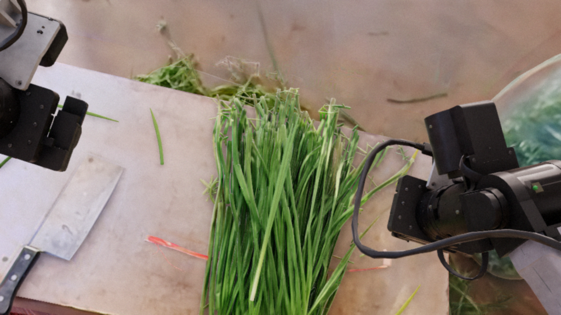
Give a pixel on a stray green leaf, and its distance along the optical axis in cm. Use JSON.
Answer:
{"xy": [158, 134], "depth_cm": 96.3}

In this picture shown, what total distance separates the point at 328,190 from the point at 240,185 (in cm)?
14.9

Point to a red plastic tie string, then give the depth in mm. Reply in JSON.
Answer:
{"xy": [170, 244], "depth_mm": 870}

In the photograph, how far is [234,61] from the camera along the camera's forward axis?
4.828ft

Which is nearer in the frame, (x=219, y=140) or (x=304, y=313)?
(x=304, y=313)

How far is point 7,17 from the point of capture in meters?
0.50

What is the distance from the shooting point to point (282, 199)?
889 millimetres

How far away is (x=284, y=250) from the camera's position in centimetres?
85.0

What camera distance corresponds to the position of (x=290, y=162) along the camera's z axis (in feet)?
3.10

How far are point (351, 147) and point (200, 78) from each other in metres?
0.54

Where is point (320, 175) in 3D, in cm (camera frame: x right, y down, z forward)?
(6.4, 2.9, 94.2)

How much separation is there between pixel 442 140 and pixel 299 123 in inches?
18.08

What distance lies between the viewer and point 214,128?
97.9cm

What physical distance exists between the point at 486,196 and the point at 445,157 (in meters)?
0.09

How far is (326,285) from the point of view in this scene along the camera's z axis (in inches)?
33.00

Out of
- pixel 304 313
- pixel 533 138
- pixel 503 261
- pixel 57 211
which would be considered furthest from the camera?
pixel 503 261

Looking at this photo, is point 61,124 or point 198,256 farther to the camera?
point 198,256

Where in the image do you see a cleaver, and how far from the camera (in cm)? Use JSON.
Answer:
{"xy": [57, 243], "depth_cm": 83.7}

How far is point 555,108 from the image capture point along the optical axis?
39.89 inches

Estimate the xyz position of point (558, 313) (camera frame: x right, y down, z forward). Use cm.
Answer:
(21.8, 12.2, 46.0)

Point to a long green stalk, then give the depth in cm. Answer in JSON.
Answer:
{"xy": [282, 172], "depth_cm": 90.3}
